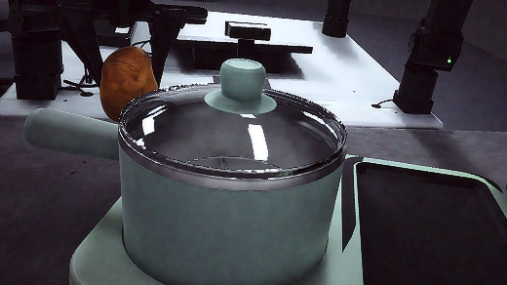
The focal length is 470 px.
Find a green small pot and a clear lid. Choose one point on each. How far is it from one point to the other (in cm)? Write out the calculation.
Green small pot: pixel (192, 233), depth ~ 27.8 cm
Clear lid: pixel (186, 127), depth ~ 28.6 cm
Gap in the image plane ~ 6.3 cm
Depth gap = 28.6 - 27.8 = 0.8 cm
Straight-line distance = sqrt(gap in the image plane**2 + depth gap**2) = sqrt(6.3**2 + 0.8**2) = 6.4 cm
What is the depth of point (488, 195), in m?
0.482
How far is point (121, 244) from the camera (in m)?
0.329
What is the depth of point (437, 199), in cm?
47.3
